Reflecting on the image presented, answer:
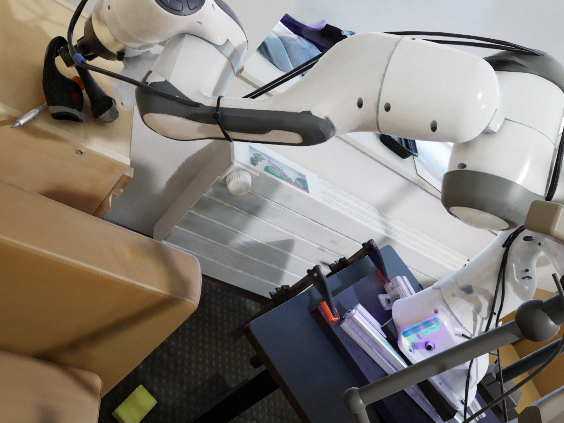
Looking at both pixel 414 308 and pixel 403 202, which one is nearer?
pixel 414 308

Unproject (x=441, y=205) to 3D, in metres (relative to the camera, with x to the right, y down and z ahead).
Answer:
(0.519, -0.019, 1.801)

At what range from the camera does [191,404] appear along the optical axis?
1620 mm

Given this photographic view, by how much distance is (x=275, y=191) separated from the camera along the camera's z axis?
4.942ft

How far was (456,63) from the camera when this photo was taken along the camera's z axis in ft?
1.848

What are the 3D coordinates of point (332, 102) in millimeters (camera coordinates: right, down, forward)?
(55, -119, 604)

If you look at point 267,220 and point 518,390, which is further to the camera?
point 267,220

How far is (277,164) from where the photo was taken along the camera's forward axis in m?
1.531

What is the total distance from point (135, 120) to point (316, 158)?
515 mm

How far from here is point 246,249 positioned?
1.668 m

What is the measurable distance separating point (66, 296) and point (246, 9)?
76.3 cm

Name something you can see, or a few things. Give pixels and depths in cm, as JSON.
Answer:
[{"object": "orange handled screwdriver", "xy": [34, 112], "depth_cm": 84.8}, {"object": "black sock", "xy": [58, 100], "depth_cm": 87.6}, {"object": "yellow sponge", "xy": [139, 400], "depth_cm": 149.4}, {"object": "thermostat knob", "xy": [242, 178], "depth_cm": 140.5}]

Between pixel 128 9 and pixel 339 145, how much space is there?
3.270ft

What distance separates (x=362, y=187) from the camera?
1.710 metres

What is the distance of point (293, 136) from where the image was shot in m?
0.637

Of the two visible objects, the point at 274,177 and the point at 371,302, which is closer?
the point at 371,302

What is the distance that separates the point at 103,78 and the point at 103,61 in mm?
56

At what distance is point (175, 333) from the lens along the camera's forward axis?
5.713ft
